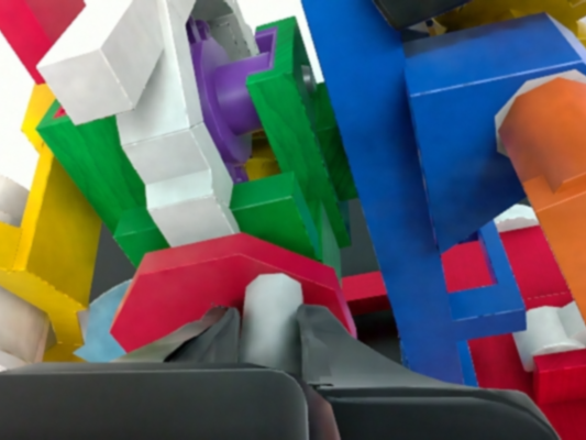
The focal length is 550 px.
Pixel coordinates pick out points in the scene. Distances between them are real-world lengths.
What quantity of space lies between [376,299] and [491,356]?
74 mm

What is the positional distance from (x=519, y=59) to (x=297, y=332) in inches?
2.77

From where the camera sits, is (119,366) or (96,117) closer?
(119,366)

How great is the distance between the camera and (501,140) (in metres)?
0.112

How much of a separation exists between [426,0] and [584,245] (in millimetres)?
53

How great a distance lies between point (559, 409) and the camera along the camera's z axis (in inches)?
8.86

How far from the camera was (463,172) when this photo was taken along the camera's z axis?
0.122 metres

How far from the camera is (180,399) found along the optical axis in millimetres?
23

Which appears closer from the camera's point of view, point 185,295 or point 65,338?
point 185,295

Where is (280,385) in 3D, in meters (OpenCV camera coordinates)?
(-0.001, 0.007, 0.024)

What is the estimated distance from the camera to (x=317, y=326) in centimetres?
9.8

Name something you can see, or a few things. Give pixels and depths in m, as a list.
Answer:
- mast (456, 161): 0.120 m

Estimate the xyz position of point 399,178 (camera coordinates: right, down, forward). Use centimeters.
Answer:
(2.7, -1.0, 13.9)

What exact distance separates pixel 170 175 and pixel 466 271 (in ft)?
0.684

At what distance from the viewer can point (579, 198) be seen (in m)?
0.088

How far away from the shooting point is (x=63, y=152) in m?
0.147

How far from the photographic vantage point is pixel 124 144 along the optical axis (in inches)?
4.67

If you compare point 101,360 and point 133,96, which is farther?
point 101,360
